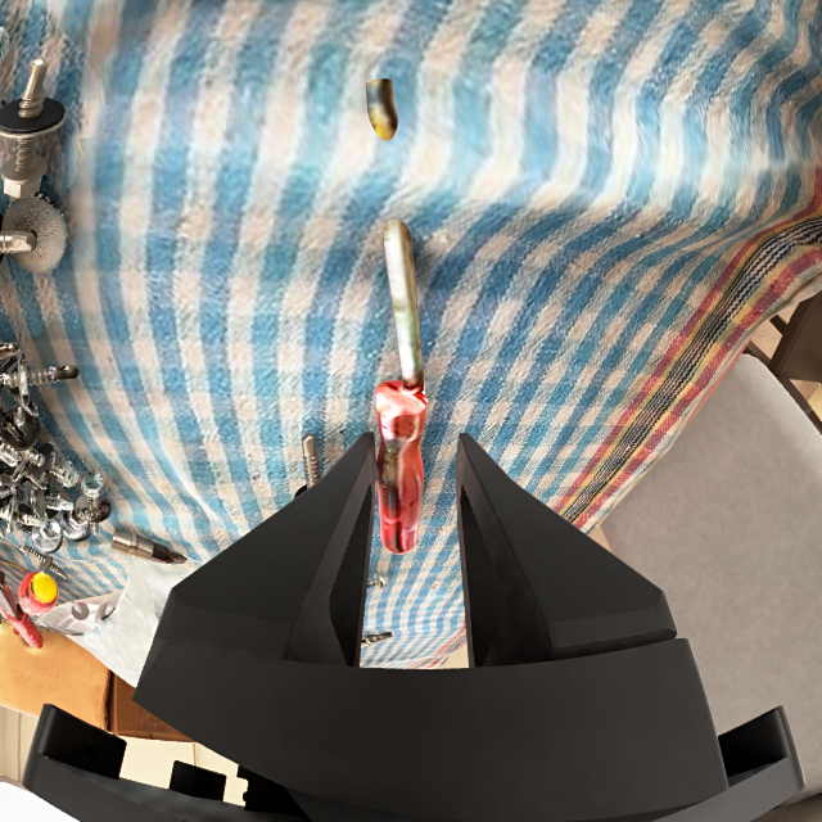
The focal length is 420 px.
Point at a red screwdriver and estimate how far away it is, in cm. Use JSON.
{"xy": [396, 429], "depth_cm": 10.0}
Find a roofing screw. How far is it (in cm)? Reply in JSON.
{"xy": [95, 511], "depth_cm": 11.3}
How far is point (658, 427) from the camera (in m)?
0.15
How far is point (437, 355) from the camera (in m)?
0.10
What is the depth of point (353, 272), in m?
0.08
